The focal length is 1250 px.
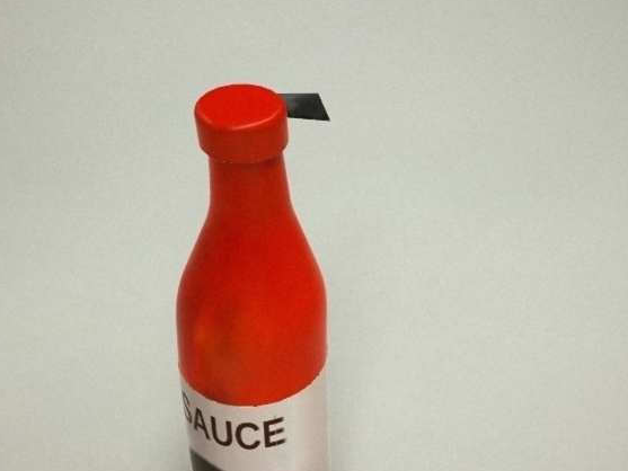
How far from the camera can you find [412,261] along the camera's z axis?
1.238ft

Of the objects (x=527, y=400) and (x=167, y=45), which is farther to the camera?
(x=167, y=45)

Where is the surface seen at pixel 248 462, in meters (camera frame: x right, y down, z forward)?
(-0.013, 0.046, 0.253)

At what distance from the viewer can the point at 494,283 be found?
14.50 inches

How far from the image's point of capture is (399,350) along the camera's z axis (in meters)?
0.344

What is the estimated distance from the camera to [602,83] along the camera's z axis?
0.467m

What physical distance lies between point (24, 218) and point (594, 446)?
0.632ft

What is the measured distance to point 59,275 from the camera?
0.374 meters

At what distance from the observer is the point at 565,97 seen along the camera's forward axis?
1.505ft

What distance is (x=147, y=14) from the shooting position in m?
0.520

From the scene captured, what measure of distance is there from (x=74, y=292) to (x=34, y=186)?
6.1 centimetres

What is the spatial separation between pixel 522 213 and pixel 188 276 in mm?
180

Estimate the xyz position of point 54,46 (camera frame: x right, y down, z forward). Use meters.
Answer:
(-0.103, -0.075, 0.496)

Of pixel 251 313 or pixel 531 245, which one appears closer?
pixel 251 313

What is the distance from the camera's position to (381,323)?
354 millimetres

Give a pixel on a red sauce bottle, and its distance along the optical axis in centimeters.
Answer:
(251, 463), 25.3 centimeters

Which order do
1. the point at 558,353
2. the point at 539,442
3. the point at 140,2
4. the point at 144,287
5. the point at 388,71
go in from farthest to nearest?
the point at 140,2
the point at 388,71
the point at 144,287
the point at 558,353
the point at 539,442

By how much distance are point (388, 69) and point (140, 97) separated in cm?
9.5
